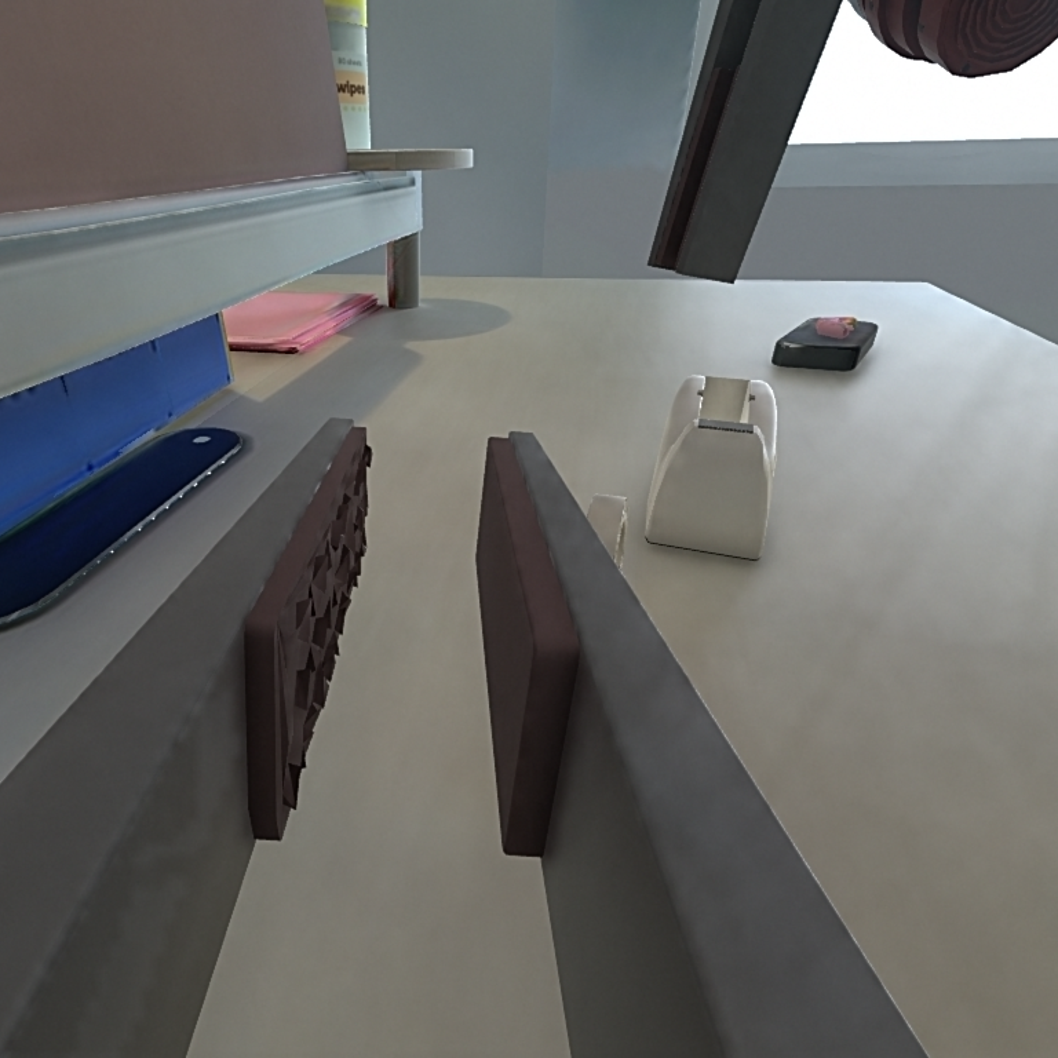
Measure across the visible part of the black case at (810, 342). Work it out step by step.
True size ≈ 7.8 cm
Opposite edges: (777, 340), (870, 347)
Size in the image = √((870 − 777)² + (347 − 340)²) = 93 px
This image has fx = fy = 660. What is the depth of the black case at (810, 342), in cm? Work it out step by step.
Distance = focal length × true size ÷ size in the image = 660 × 7.8 ÷ 93 = 55.4 cm
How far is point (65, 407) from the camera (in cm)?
34.1
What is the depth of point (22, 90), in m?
0.251
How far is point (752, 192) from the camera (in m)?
0.196
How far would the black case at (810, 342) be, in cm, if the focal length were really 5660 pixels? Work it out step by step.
Distance = focal length × true size ÷ size in the image = 5660 × 7.8 ÷ 93 = 474.7 cm
